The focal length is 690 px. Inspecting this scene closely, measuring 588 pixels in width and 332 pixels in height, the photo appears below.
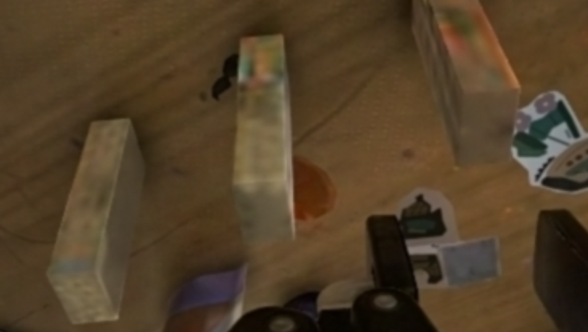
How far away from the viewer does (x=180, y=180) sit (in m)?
0.29

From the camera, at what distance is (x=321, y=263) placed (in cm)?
32.6

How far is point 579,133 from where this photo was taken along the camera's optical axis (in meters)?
0.28

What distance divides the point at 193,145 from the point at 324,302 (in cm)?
15.6

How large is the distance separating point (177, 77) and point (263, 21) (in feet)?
0.13

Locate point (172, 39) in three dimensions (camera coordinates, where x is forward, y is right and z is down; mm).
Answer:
(246, -42, -44)

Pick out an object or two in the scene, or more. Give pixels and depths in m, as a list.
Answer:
- wooden block [451, 61]: 0.182 m

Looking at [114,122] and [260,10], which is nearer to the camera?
[260,10]

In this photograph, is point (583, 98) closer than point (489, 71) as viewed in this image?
No

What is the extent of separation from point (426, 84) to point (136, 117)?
11.1cm

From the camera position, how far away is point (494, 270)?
0.33m

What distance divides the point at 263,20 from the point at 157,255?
0.13m

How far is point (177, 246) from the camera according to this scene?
315mm

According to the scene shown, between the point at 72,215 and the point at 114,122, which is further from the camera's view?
the point at 114,122

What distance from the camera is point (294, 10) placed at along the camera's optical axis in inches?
9.42

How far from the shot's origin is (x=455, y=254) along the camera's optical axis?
0.32 metres

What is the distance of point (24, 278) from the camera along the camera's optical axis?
1.070ft

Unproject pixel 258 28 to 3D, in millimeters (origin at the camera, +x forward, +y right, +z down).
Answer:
(243, -12, -48)
